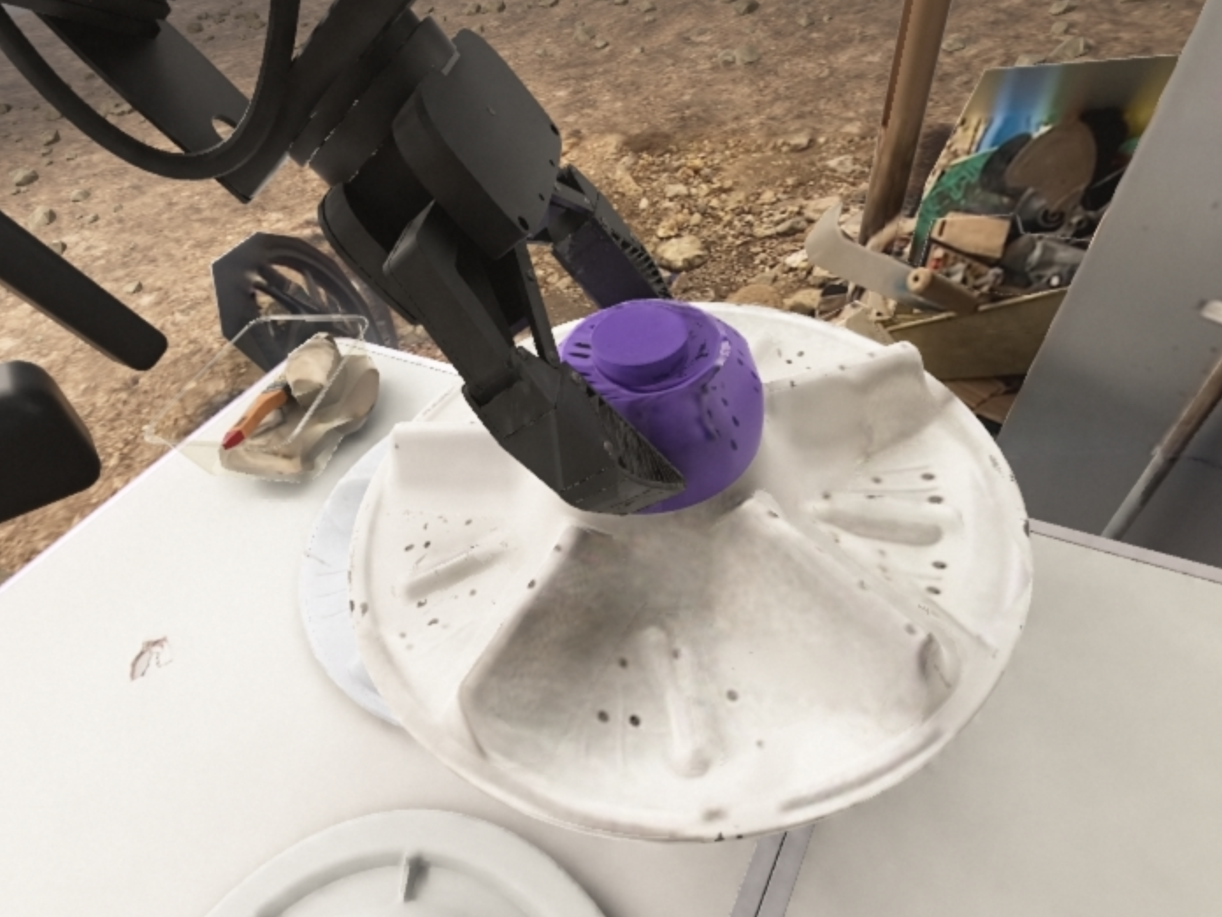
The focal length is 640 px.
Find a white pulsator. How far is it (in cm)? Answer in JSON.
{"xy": [850, 594], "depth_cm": 22.9}
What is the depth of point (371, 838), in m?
0.337
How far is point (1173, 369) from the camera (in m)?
0.761
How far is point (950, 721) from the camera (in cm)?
22.7
